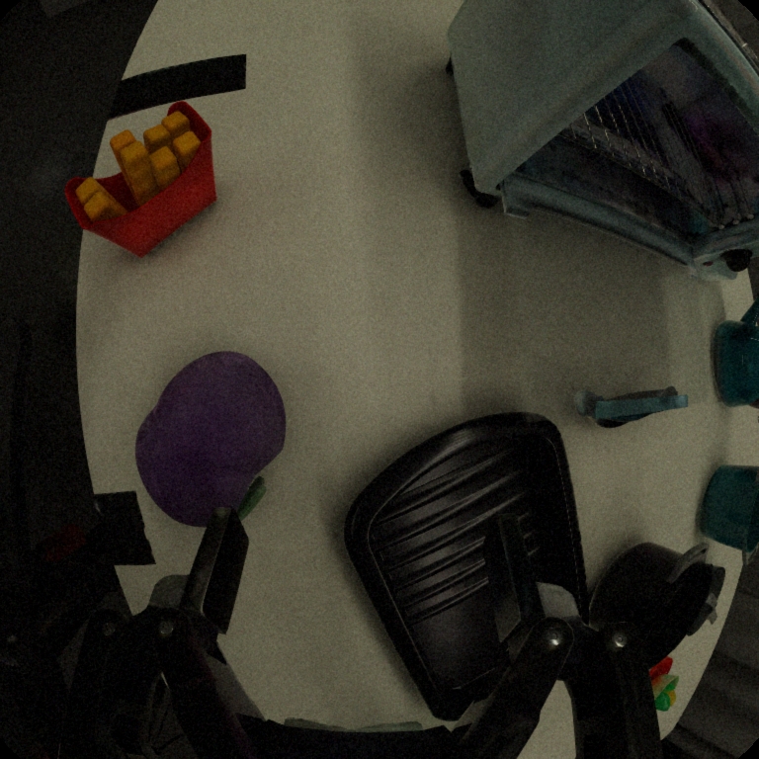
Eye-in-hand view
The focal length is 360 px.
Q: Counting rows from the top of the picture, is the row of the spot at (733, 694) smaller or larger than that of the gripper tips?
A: larger
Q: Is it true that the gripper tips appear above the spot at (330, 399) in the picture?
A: no
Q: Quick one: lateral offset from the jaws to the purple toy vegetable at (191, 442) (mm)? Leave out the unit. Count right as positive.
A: -70
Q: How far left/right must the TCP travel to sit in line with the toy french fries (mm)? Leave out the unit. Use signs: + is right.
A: -125
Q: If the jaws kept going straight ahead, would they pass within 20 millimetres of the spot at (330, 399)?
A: no
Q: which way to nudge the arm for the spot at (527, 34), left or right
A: right
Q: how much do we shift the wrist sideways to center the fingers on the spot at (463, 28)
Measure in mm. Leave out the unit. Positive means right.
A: 71
